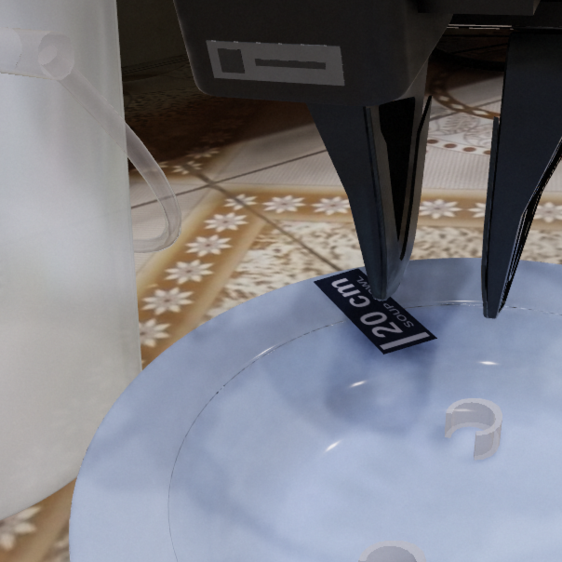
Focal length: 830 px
**Question:** Measure the surface at (322, 448) to the small white plastic clip seen at (491, 420), straight line. Tell me briefly.
**Answer:** About 0.052 m.

**Question:** Measure the surface at (322, 375) to the surface at (231, 70), straight line. Tell me briefly.
**Answer:** About 0.140 m.

**Question:** Measure the surface at (368, 204) to the surface at (335, 15), straight line. Tell me briefly.
**Answer:** About 0.095 m.

**Question:** Measure the surface at (205, 68) to the surface at (437, 385), straight line. Tell me briefly.
**Answer:** About 0.155 m.

**Question:** How much extra depth does the small white plastic clip seen at (491, 420) have over the surface at (205, 68)? Answer in a sentence.
**Answer:** It's 0.102 m farther away.

**Question:** For this image, determine the depth of the surface at (231, 70). Tell me briefly.
**Answer:** Close to 0.147 m.

